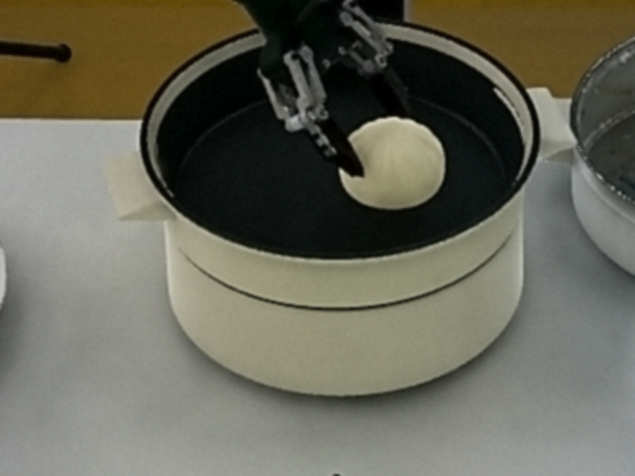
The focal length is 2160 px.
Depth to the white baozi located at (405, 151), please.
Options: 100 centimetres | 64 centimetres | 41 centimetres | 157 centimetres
157 centimetres
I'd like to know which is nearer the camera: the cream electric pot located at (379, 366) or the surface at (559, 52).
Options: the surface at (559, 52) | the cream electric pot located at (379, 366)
the cream electric pot located at (379, 366)
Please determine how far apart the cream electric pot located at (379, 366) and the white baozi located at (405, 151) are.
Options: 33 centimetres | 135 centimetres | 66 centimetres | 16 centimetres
16 centimetres
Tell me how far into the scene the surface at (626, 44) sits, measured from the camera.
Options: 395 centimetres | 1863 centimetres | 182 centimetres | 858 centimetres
182 centimetres
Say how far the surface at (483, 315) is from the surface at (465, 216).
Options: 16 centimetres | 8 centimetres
8 centimetres
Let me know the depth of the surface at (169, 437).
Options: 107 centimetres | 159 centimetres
159 centimetres
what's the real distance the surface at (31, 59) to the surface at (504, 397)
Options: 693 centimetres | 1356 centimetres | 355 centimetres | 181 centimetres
181 centimetres
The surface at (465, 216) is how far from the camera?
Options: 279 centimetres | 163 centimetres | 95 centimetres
163 centimetres
